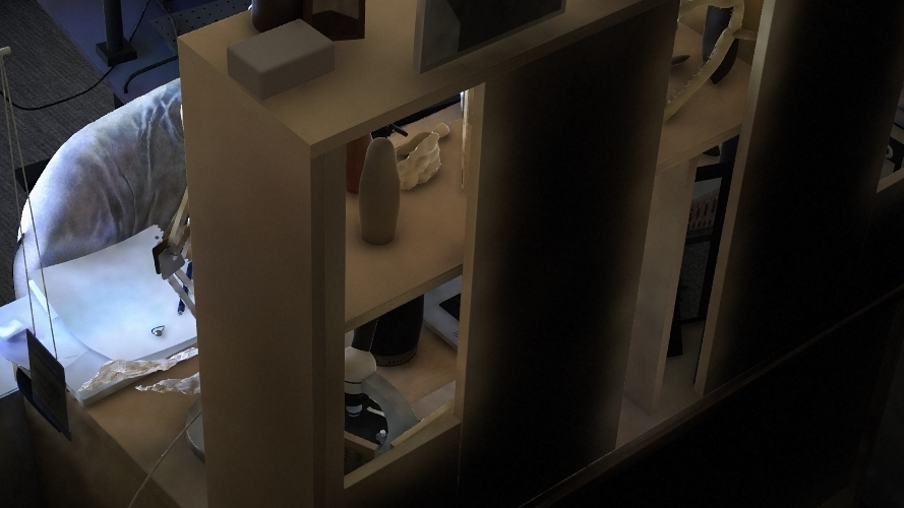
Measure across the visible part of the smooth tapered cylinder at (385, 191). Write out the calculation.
True size ≈ 4.7 cm
Opposite edges: (358, 191), (400, 191)
Size in pixels = 400 - 358 = 42 px
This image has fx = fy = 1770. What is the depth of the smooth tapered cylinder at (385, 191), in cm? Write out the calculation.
Depth = focal length * true size / size in pixels = 1770 * 4.7 / 42 = 198.1 cm
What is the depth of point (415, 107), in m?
1.812
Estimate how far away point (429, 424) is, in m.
2.182
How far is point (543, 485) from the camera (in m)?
2.393
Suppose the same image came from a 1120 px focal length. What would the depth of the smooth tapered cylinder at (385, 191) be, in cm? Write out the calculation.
Depth = focal length * true size / size in pixels = 1120 * 4.7 / 42 = 125.3 cm
